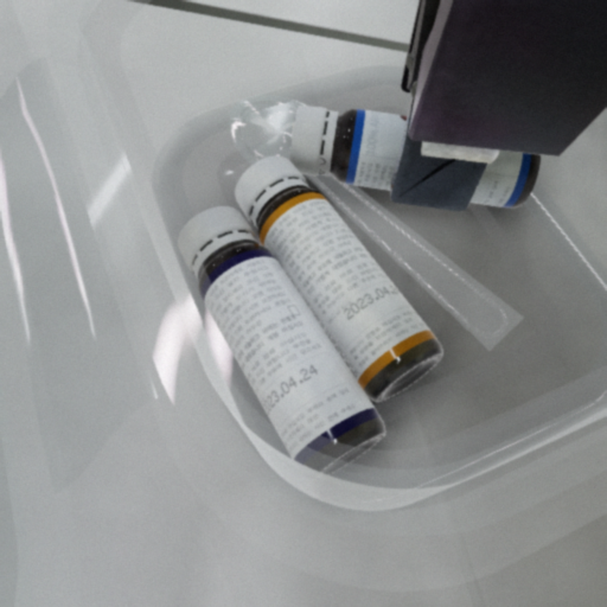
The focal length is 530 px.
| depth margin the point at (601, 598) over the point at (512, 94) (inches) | 2.1 |
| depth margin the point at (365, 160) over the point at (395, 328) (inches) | 1.3 |
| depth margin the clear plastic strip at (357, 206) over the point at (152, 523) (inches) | 1.7 |
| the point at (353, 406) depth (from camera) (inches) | 4.9 |
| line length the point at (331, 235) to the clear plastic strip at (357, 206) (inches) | 1.4 |
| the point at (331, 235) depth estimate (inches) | 5.8 |
